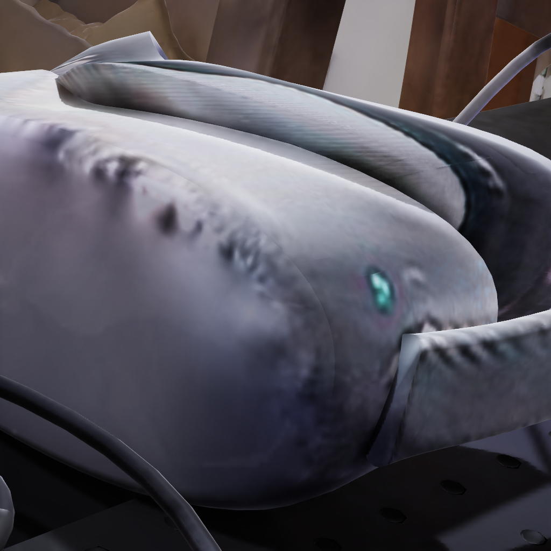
I want the depth gap: how far behind the spot at [321, 540] is the spot at [267, 34], in inches? approx. 32.2 inches
If I'm looking through this camera, how far away is the spot at [155, 359], in inches? approx. 16.8 inches
How far away does the spot at [223, 335] sit from the point where this was shot, in inches? approx. 16.4 inches
